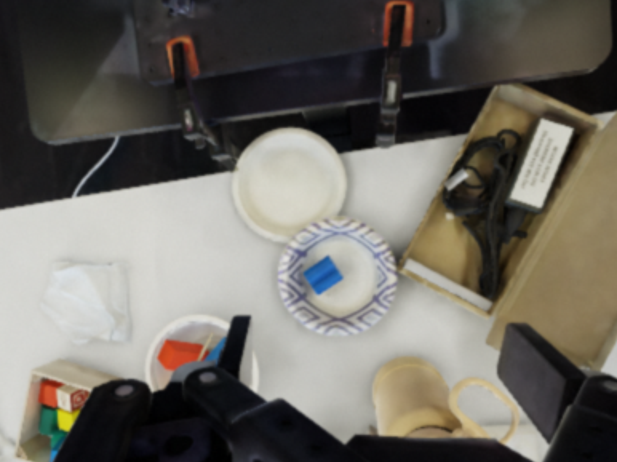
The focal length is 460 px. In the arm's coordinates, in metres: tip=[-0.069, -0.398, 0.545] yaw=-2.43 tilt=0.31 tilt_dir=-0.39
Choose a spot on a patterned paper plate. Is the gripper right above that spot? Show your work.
Patterned paper plate: at (378, 261)
Spot straight below the gripper: (363, 265)
Error right in the picture ≈ 0.018 m
Error up in the picture ≈ 0.006 m
Picture right, in the arm's axes = (cos(yaw), sin(yaw)) = (cos(-2.43), sin(-2.43)) = (-0.757, -0.653)
Picture up, in the arm's axes = (-sin(yaw), cos(yaw)) = (0.653, -0.757)
Move = error right * picture right + error up * picture up = 0.018 * (-0.757, -0.653) + 0.006 * (0.653, -0.757) = (-0.010, -0.016) m
New position = tip + move = (-0.069, -0.398) + (-0.010, -0.016) = (-0.079, -0.414) m
Distance to move = sqrt((-0.010)^2 + (-0.016)^2) = 0.019 m
Lined up (within 0.02 m)? 0.019 < 0.02, so yes
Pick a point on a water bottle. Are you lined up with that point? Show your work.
Water bottle: at (416, 400)
Spot straight below the gripper: (363, 265)
Error right in the picture ≈ 0.054 m
Error up in the picture ≈ -0.122 m
Picture right, in the arm's axes = (cos(yaw), sin(yaw)) = (cos(-2.43), sin(-2.43)) = (-0.757, -0.653)
Picture up, in the arm's axes = (-sin(yaw), cos(yaw)) = (0.653, -0.757)
Move = error right * picture right + error up * picture up = 0.054 * (-0.757, -0.653) + (-0.122) * (0.653, -0.757) = (-0.121, 0.057) m
New position = tip + move = (-0.069, -0.398) + (-0.121, 0.057) = (-0.190, -0.341) m
Distance to move = sqrt((-0.121)^2 + 0.057^2) = 0.134 m
Lined up (within 0.02 m)? 0.134 >= 0.02, so no
